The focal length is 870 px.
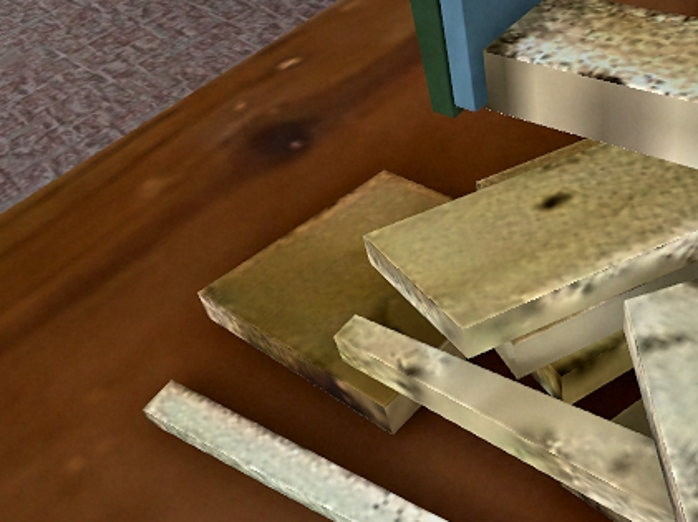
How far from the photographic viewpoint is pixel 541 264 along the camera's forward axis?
5.07 inches

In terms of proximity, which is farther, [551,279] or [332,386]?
[332,386]

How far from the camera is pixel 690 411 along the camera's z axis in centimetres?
10.5

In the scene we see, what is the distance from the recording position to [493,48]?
4.17 inches

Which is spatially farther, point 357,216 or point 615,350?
point 357,216

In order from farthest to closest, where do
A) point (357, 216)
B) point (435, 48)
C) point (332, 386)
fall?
point (357, 216), point (332, 386), point (435, 48)

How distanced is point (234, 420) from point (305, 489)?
0.020 m

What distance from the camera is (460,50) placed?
0.105m

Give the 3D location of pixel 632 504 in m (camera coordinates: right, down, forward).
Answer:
(0.037, 0.032, 0.110)

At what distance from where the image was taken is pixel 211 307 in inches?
6.55

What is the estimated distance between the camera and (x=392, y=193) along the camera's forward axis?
176mm

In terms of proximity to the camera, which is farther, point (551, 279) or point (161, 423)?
point (161, 423)

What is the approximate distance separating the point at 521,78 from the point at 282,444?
0.070 meters

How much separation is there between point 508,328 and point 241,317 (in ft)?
0.176

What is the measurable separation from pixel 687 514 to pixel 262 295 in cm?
8.8

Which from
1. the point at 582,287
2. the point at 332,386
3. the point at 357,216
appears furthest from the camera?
the point at 357,216

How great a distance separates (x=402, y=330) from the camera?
0.486 ft

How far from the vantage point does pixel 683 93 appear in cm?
9.2

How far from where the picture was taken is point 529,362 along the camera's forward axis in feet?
0.433

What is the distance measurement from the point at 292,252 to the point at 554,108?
0.248ft

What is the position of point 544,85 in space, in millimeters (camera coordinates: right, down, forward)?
(23, -21, 103)

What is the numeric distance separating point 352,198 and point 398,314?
3.5 cm

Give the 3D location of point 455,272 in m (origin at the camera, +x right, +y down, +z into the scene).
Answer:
(0.016, 0.002, 0.131)
